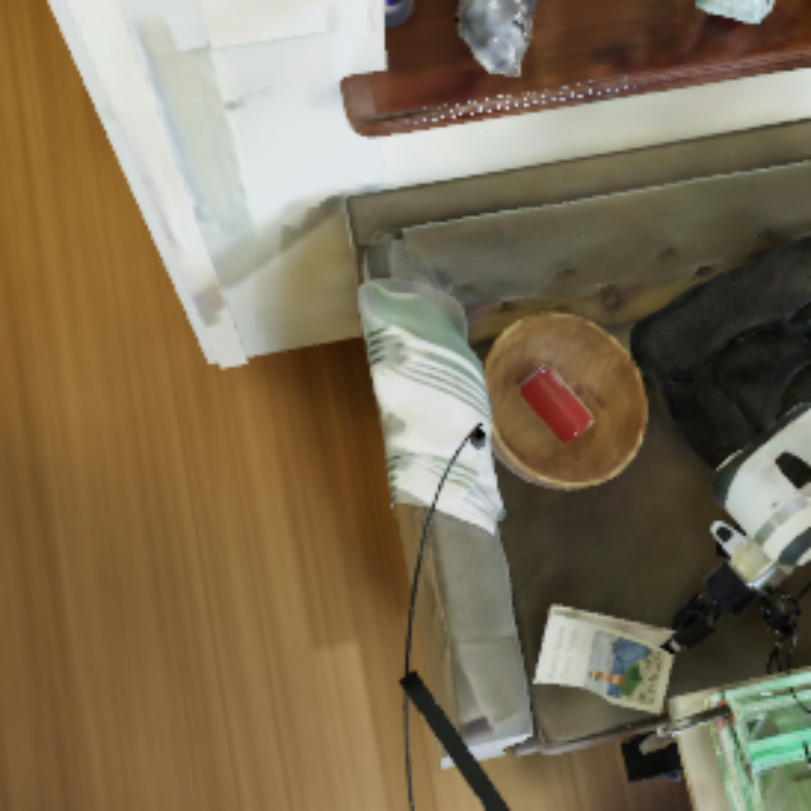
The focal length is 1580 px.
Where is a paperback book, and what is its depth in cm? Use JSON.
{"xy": [640, 679], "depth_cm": 238.5}
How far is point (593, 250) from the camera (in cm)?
236.5
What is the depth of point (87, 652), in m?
2.81
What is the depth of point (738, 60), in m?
2.07
